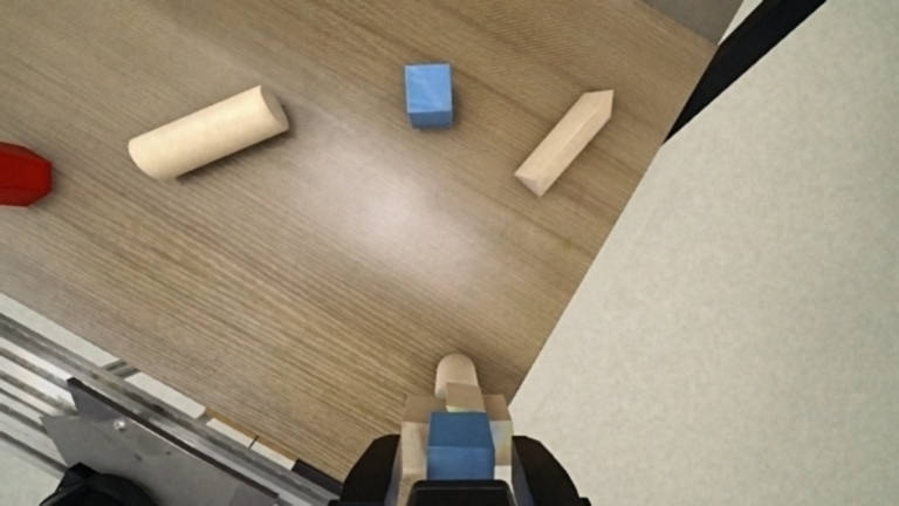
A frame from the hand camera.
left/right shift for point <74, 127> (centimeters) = 28.1 left
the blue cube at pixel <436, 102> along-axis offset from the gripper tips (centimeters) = 6.4
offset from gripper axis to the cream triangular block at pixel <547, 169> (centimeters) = 6.4 right; 15.2 up
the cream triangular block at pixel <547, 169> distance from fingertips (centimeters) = 18.1
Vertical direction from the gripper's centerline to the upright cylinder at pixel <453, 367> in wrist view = up
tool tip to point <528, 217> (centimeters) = 16.4
